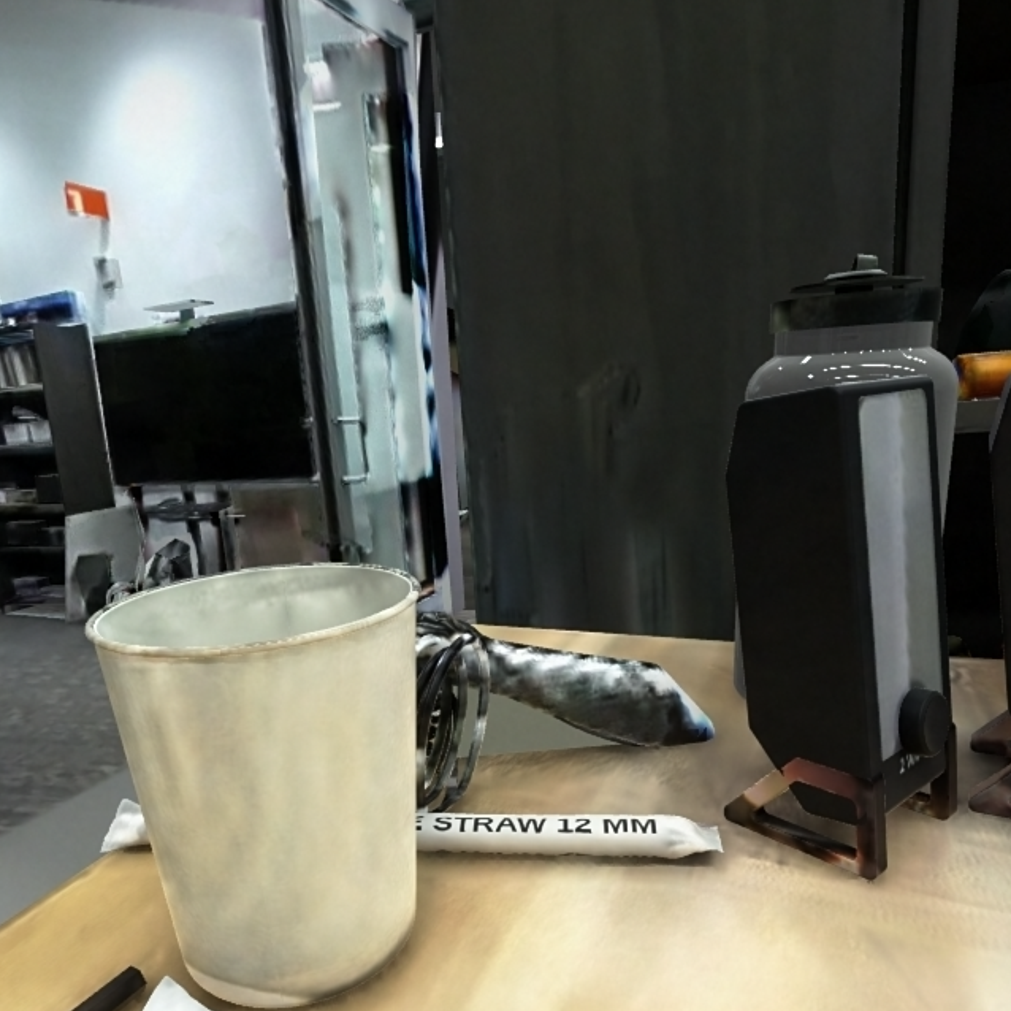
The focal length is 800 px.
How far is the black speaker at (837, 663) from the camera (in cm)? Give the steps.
Real span ≈ 16.8 cm
Edges: (832, 385), (842, 868)
Apparent span = √((842 − 832)² + (868 − 385)²) = 483 px
Depth = focal length × real span ÷ apparent span = 800 × 16.8 ÷ 483 = 27.8 cm
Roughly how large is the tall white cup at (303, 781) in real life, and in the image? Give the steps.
Real span ≈ 14.5 cm
Edges: (240, 569), (364, 982)
Apparent span = √((364 − 240)² + (982 − 569)²) = 431 px
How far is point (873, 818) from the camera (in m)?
0.269
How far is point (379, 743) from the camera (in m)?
0.228
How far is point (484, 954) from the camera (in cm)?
25.6
